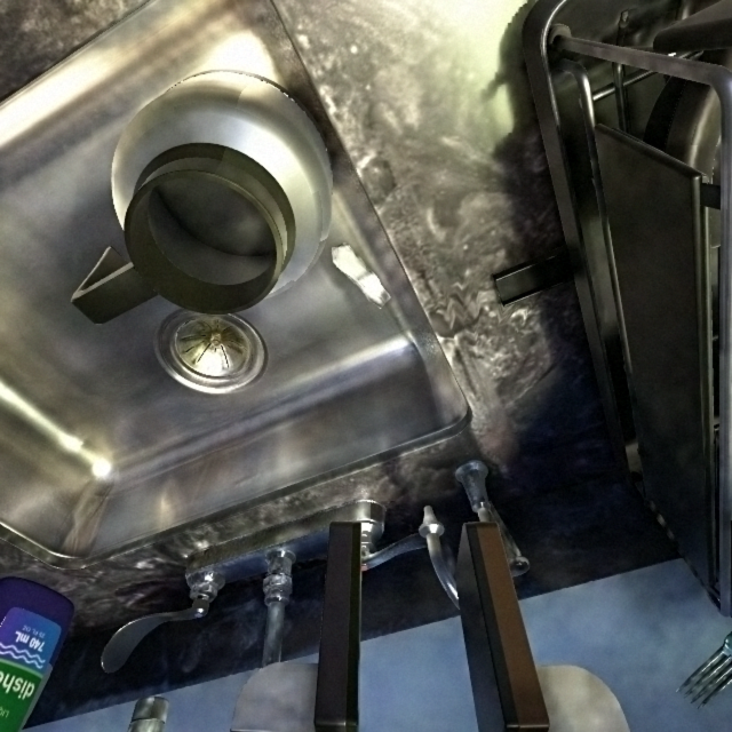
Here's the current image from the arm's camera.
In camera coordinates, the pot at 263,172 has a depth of 0.317 m.
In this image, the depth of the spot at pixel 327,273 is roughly 0.511 m.
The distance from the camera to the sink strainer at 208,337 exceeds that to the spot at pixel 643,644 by 0.180 m.
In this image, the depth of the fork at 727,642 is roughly 0.334 m.
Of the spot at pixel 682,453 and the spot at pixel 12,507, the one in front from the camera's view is the spot at pixel 682,453.
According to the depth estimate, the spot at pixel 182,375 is 0.591 m from the camera.
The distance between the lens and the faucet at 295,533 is 0.523 m.
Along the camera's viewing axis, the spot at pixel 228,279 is 0.438 m out.
